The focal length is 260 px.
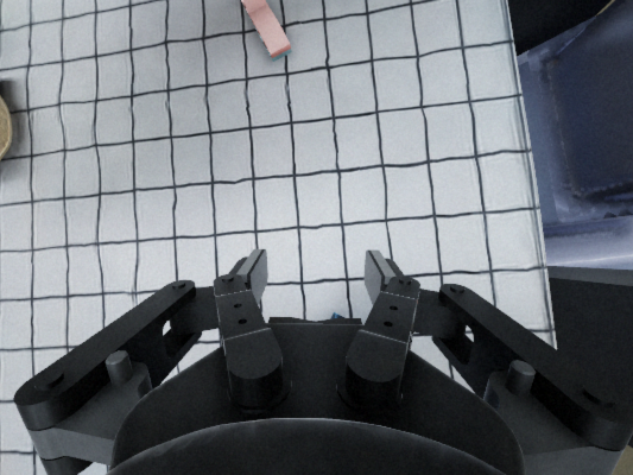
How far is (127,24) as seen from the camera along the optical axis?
0.834 ft

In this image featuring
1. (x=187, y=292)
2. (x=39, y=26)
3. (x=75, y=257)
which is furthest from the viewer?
(x=39, y=26)

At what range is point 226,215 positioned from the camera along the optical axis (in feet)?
0.77

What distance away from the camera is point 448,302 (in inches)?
3.96

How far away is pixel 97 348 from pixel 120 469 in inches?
2.32

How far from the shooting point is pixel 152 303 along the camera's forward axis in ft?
0.30

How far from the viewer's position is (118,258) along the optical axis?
237mm

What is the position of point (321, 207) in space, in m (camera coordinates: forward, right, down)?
(0.229, 0.003, -0.026)

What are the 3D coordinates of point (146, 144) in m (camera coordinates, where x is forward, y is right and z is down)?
(0.243, -0.162, -0.088)

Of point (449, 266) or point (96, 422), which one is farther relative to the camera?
point (449, 266)

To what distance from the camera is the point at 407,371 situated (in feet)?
0.22

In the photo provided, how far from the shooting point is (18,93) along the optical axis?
0.841ft

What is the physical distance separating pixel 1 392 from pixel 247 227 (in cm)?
28.6

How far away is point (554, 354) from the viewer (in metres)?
0.07

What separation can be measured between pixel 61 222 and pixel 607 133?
1.892 feet

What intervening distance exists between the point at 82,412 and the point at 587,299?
38.6 cm

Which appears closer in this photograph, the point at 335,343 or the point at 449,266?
the point at 335,343
